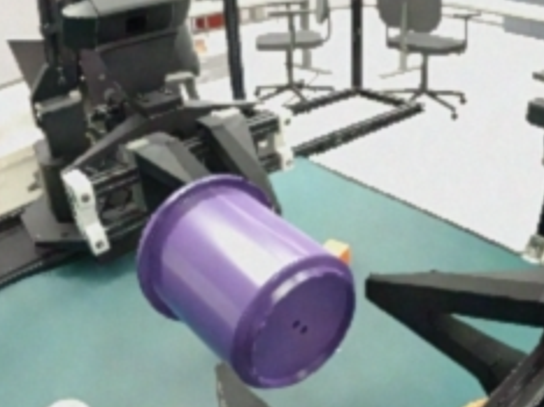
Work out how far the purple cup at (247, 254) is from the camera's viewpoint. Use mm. 167mm
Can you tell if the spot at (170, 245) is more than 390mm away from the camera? no
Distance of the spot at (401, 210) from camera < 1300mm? yes
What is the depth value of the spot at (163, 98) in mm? 295mm
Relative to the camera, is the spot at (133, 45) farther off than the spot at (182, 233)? yes
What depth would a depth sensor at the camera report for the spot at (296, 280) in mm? 158mm
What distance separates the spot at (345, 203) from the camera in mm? 611mm
